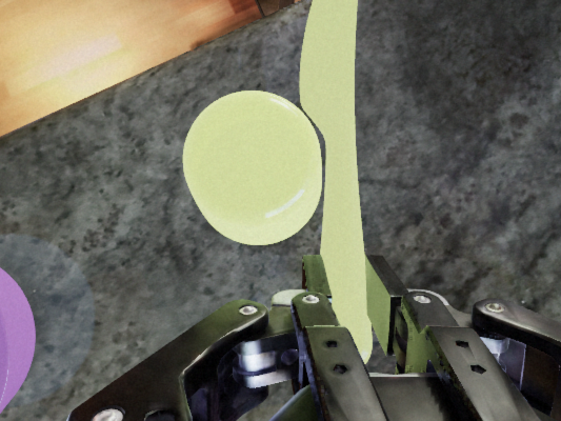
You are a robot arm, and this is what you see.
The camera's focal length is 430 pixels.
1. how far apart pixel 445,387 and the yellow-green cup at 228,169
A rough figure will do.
~11cm
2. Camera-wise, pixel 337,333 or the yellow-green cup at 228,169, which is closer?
pixel 337,333
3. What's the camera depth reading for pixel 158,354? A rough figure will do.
~10cm
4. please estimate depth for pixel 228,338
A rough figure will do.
~11cm
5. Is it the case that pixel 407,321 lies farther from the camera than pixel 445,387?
yes
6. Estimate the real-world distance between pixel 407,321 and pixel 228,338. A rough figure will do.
~5cm
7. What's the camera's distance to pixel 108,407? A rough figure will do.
~8cm
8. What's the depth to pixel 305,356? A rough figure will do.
~10cm
